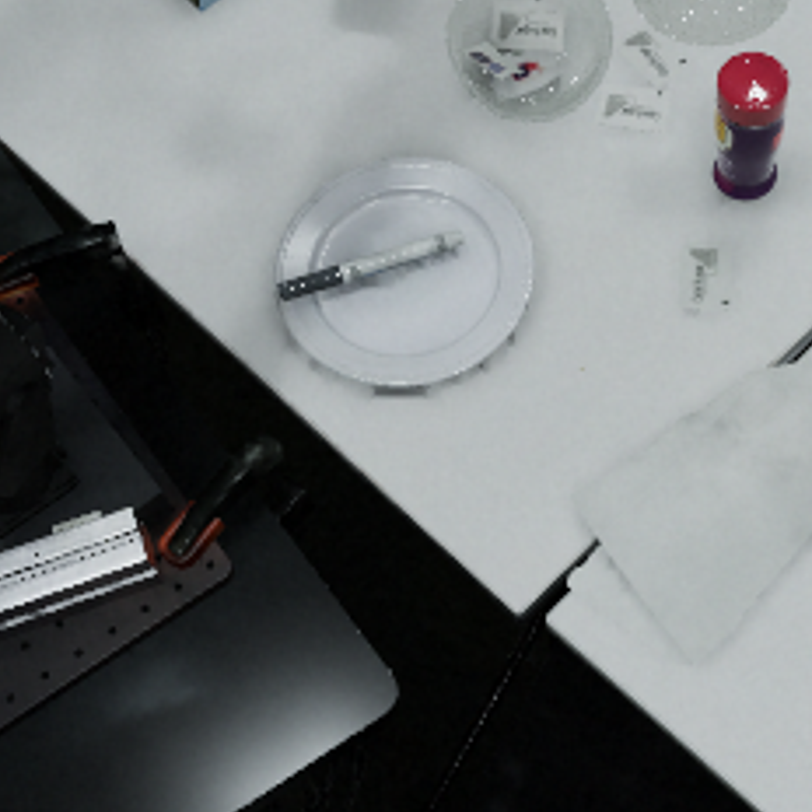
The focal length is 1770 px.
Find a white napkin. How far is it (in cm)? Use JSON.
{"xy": [684, 544], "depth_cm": 120.2}
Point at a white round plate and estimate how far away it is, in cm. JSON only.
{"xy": [425, 299], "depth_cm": 128.1}
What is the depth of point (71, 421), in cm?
118.3
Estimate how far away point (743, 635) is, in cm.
118.5
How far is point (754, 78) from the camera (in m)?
1.21
